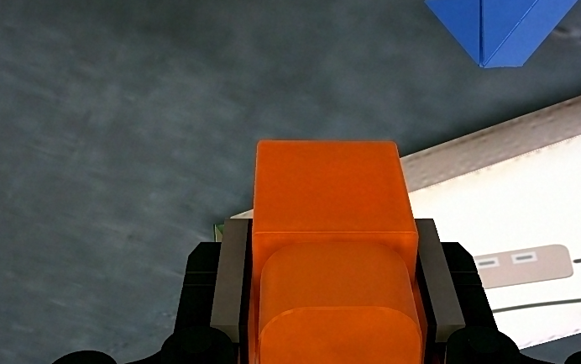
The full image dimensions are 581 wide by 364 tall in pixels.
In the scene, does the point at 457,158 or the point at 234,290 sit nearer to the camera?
the point at 234,290

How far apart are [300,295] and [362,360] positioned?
0.016m

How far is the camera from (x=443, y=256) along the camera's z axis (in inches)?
6.29

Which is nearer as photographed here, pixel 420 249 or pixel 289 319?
pixel 289 319

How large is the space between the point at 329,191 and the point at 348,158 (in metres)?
0.014

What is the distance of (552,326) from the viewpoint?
35.9cm

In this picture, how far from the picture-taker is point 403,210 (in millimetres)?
157

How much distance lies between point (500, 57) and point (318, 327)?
0.140 metres

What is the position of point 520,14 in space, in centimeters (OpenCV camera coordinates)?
(6.6, -4.8, 23.4)

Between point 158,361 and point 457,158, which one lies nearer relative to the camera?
point 158,361

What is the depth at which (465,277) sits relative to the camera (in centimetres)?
16.1

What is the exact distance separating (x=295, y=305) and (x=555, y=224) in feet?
0.684

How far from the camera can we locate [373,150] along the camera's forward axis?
178 millimetres

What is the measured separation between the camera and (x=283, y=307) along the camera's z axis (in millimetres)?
136

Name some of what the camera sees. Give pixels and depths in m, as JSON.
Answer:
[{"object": "orange block", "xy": [304, 207], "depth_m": 0.158}]

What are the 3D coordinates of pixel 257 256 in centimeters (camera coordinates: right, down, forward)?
(-0.6, 1.4, 15.2)

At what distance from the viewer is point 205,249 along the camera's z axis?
0.554 feet

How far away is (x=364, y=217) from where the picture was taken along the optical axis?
155 mm
